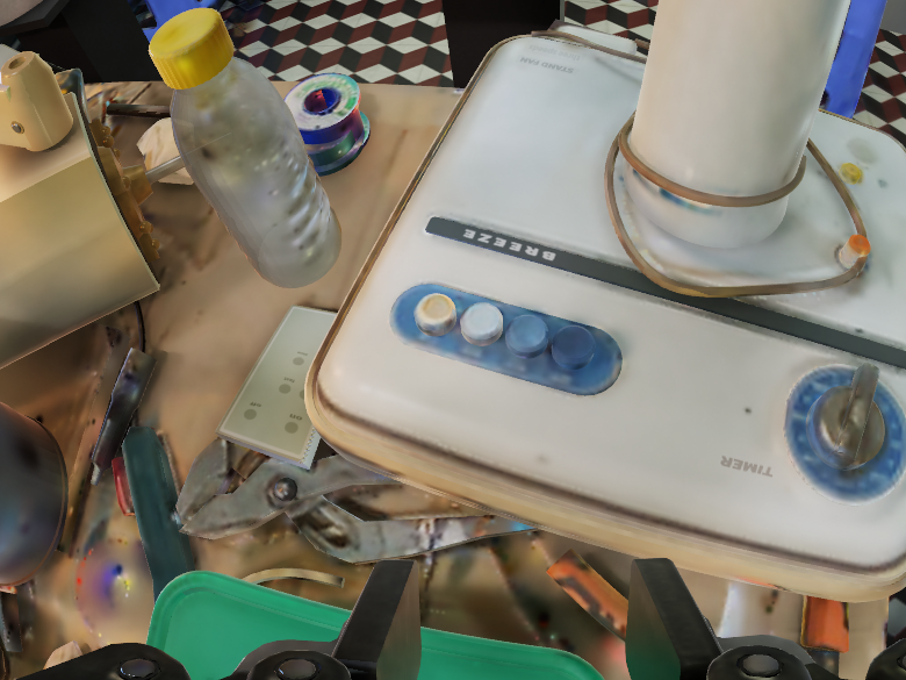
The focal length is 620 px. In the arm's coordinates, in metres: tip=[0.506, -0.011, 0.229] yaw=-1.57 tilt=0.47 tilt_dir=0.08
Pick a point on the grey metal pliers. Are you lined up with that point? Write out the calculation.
Grey metal pliers: pixel (331, 522)
Where the gripper would land: (529, 604)
Error right in the picture ~ -0.087 m
Error up in the picture ~ 0.033 m
Picture right, in the arm's axes = (cos(yaw), sin(yaw)) = (cos(-1.57), sin(-1.57)) = (0.001, -1.000)
Picture up, in the arm's axes = (-sin(yaw), cos(yaw)) = (1.000, 0.001)
Move = error right * picture right + error up * picture up = -0.087 * (0.001, -1.000) + 0.033 * (1.000, 0.001) = (0.033, 0.087) m
Target = tip + move = (0.506, -0.011) + (0.033, 0.087) = (0.539, 0.076) m
Distance to move = sqrt(0.033**2 + 0.087**2) = 0.093 m
Lined up (within 0.02 m)? 0.093 >= 0.02, so no
